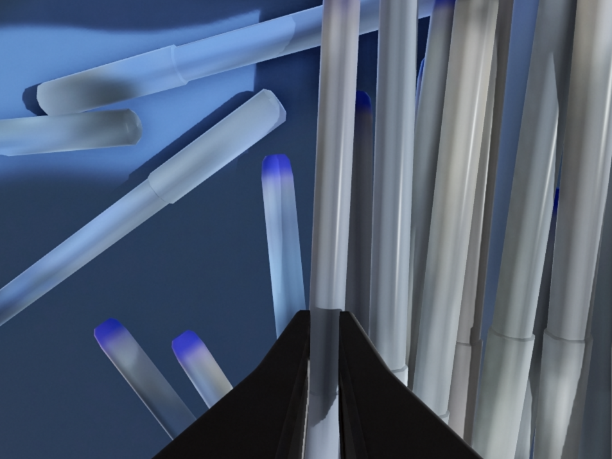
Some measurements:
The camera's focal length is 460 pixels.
1. I need the actual distance from the white pen near 462,101 to the surface at 368,180, not the on-screen one. (Unit: m) Roughly is fine. Return JSON.
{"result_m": 0.03}
2. Could you estimate how far the surface at 574,13 is from the camera in m? Roughly is fine. Return JSON.
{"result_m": 0.09}
3. Give me the range from the camera to the surface at 589,66. (Unit: m) Roughly is fine. Return JSON.
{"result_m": 0.09}
